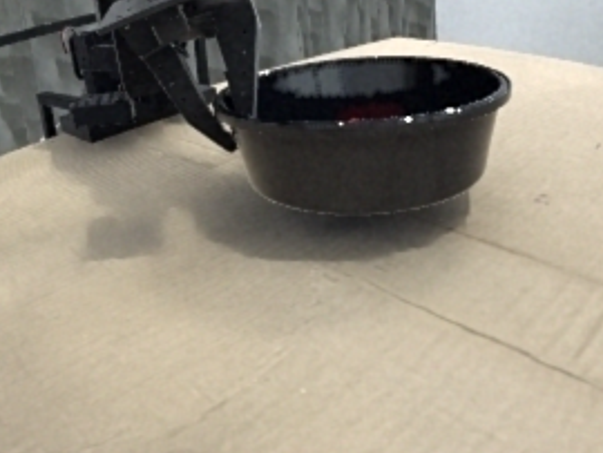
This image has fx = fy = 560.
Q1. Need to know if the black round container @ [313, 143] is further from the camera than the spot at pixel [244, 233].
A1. No

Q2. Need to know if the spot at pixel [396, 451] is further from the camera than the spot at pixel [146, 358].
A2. No

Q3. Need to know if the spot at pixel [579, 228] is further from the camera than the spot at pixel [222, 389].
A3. Yes

